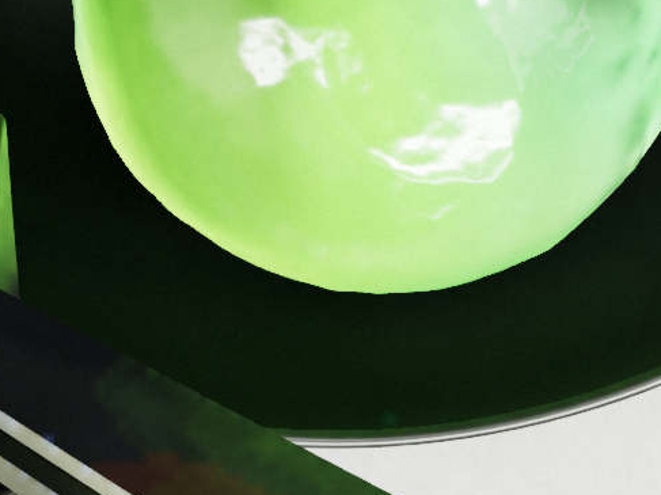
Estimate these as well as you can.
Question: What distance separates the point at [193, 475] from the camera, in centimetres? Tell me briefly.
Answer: Maybe 9.1 cm.

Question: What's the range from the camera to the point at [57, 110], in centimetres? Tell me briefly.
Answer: About 26.1 cm.

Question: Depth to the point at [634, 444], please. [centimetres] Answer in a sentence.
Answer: Its depth is about 33.4 cm.

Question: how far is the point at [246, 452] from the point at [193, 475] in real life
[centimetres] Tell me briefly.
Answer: roughly 0.3 cm

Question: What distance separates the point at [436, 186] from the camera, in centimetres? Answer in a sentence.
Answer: It's roughly 20.5 cm from the lens.

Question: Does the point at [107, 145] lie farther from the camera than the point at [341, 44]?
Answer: yes

